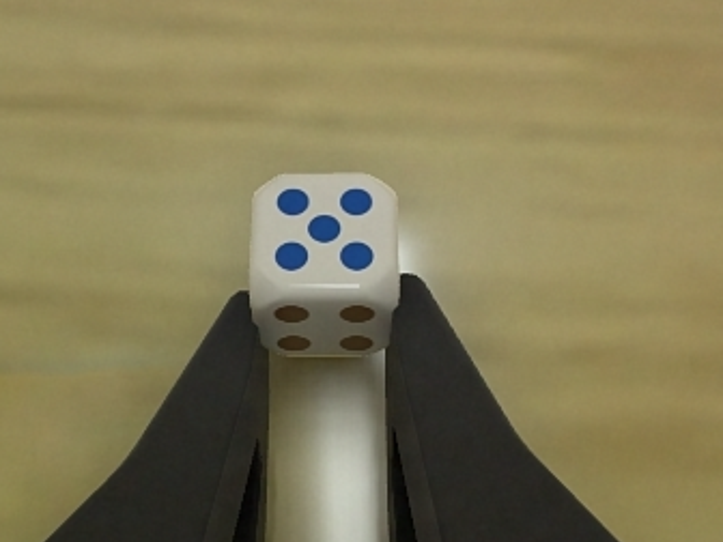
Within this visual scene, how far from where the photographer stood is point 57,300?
0.144m

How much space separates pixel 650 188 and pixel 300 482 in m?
0.059

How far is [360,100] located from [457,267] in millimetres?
27

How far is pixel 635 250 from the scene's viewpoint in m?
0.147

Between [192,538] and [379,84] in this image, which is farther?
[379,84]

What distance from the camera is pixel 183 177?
14.9 centimetres

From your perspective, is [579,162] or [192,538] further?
[579,162]

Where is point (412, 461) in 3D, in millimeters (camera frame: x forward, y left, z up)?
(88, -4, -15)

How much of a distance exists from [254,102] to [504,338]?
46 mm

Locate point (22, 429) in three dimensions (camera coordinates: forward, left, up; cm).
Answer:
(13.9, 4.2, -1.9)

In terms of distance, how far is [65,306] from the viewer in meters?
0.143

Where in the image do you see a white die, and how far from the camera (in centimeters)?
(330, 284), 10.2 centimeters

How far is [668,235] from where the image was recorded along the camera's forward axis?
14.7 centimetres

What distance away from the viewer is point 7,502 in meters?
0.137

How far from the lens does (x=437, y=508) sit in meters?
0.075

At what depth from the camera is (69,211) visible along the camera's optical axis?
0.482 ft
